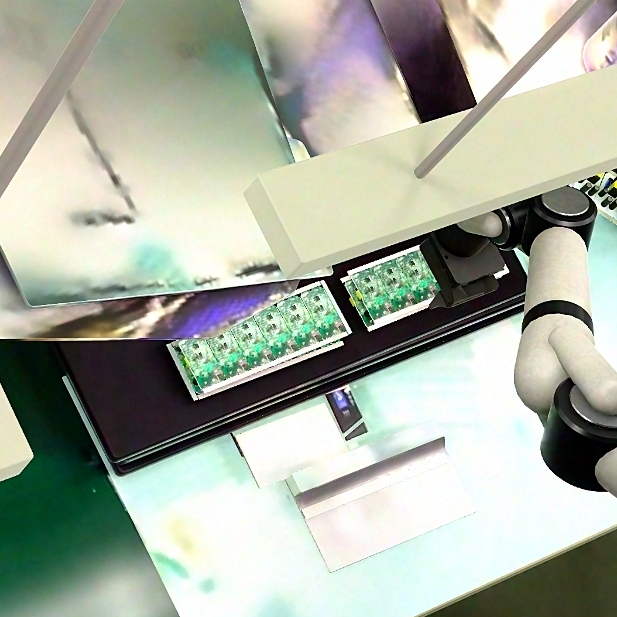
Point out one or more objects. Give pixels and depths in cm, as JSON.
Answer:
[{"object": "bent white plate", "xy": [312, 455], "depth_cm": 227.5}, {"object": "circuit board panel", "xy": [420, 288], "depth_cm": 230.7}, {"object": "green circuit board", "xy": [192, 350], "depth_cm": 216.8}]

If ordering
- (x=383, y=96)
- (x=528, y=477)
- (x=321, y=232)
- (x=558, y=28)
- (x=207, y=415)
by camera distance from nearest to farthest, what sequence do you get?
(x=558, y=28), (x=321, y=232), (x=383, y=96), (x=207, y=415), (x=528, y=477)

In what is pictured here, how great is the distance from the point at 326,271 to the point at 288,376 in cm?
40.1

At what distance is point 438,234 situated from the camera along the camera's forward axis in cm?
219.5

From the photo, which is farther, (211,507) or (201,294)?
(211,507)

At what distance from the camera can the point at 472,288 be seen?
7.283 feet

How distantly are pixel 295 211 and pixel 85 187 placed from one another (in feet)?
1.169

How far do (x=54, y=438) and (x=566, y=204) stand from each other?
1.821 feet

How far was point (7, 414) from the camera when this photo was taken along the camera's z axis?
4.163ft

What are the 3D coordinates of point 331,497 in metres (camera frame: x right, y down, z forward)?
(0.023, 0.195, 2.264)

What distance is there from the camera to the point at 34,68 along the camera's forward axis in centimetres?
181.7

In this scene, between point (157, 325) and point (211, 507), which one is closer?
point (157, 325)

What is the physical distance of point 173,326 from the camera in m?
1.777

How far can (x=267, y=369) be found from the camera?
221.4 centimetres

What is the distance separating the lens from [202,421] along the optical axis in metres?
2.178

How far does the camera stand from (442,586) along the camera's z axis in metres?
2.277

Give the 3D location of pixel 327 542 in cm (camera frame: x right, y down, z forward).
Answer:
(1.9, 23.9, 224.1)

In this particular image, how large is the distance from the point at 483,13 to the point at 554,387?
0.390 meters
